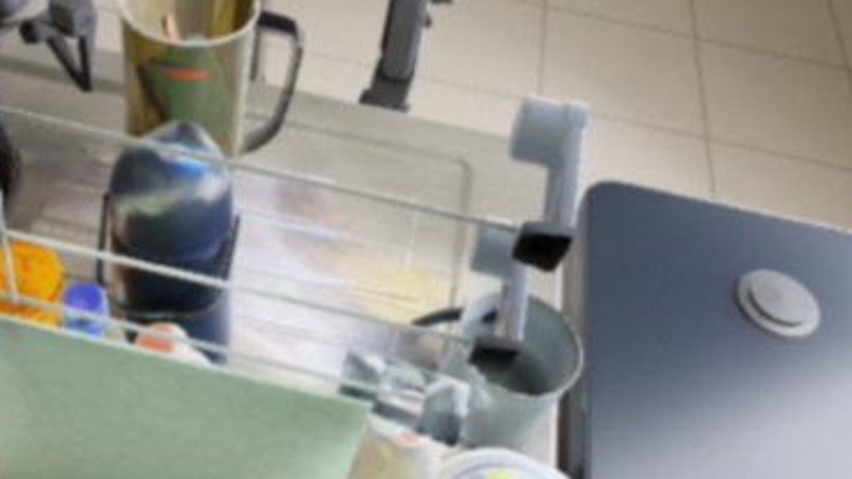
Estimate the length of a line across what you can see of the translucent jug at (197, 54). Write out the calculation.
Actual span ≈ 17.9 cm
Edge pixels: (122, 37), (296, 78)
Span in pixels = √((296 − 122)² + (78 − 37)²) = 179 px
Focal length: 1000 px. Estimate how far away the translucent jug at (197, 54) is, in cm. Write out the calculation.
Depth = focal length × actual span ÷ span in pixels = 1000 × 17.9 ÷ 179 = 100.0 cm
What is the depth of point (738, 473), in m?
0.937
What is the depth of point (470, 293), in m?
1.064
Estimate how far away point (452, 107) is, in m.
2.631
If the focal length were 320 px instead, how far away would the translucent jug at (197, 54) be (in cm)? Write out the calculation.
Depth = focal length × actual span ÷ span in pixels = 320 × 17.9 ÷ 179 = 32.0 cm
